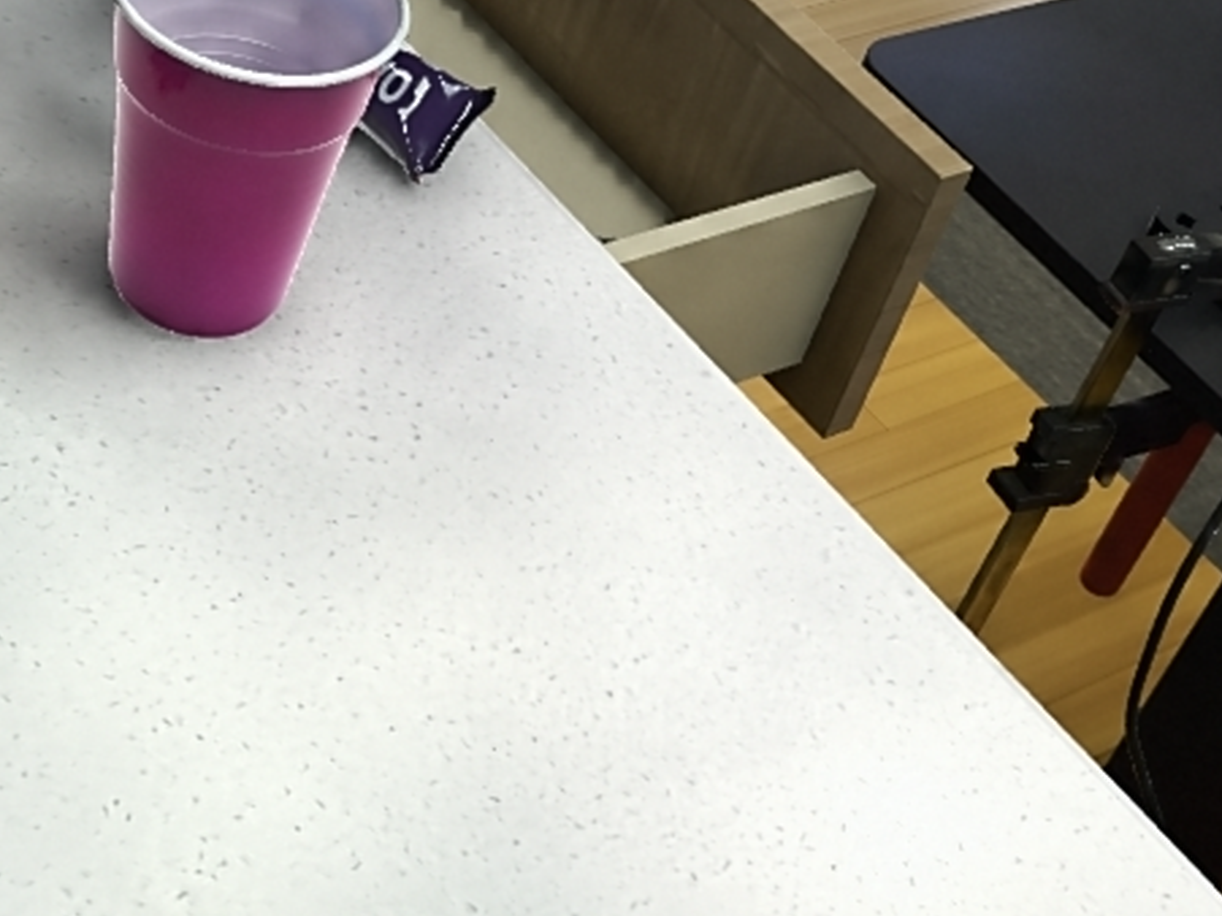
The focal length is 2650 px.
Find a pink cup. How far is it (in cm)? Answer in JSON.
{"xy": [283, 23], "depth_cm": 84.5}
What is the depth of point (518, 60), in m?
1.295
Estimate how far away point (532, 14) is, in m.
1.281
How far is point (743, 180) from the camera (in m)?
1.187
